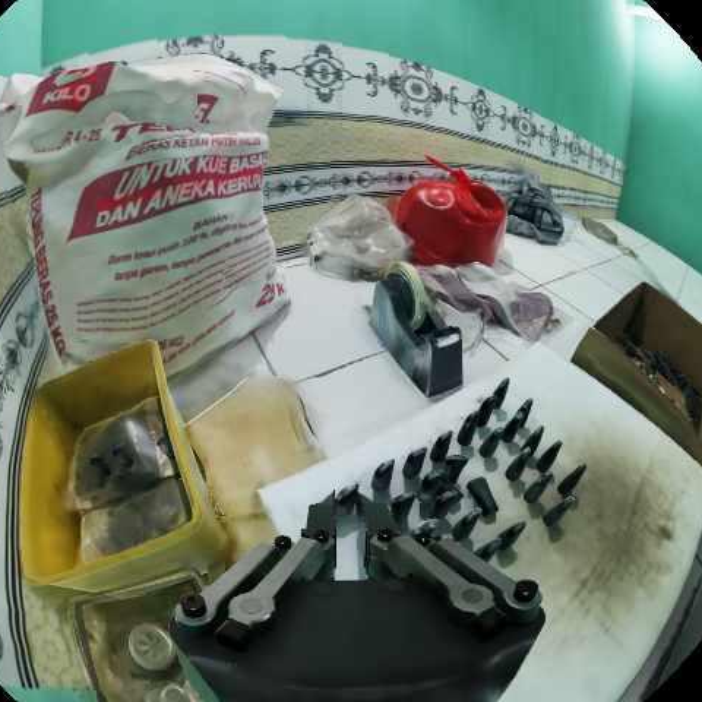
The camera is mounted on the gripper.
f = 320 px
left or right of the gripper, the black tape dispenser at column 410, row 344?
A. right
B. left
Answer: A.
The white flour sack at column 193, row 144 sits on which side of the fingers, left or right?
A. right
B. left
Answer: B.
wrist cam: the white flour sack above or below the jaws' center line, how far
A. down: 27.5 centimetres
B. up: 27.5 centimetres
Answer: B.
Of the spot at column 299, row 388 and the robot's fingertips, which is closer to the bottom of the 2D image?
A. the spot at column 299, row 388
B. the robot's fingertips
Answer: B.
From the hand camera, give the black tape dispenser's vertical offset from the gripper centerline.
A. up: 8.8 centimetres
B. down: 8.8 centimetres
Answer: A.
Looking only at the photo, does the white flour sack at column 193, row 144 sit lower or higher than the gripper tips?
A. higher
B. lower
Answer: A.
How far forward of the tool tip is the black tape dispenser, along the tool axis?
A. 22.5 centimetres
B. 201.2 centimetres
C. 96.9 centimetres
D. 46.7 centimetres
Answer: A.
